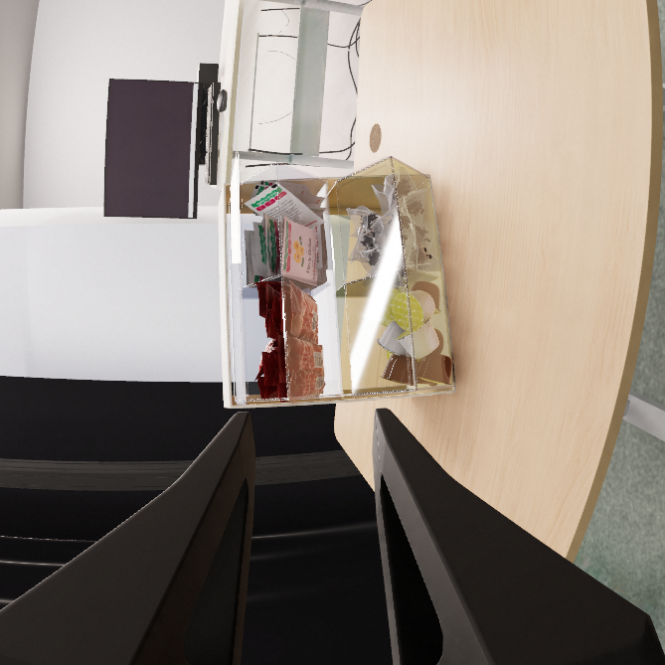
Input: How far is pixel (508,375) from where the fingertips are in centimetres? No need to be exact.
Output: 41
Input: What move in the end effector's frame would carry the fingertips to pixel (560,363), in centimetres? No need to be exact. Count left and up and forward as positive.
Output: -22, -16, 23
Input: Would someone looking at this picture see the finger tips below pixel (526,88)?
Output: yes
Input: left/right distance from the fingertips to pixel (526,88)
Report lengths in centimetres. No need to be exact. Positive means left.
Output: -21
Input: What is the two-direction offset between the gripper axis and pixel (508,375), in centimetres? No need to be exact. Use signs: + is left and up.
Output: -20, -21
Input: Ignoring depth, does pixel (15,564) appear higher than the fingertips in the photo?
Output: no
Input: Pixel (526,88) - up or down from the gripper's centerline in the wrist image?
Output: up
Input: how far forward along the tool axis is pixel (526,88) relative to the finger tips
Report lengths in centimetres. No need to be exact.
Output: 38
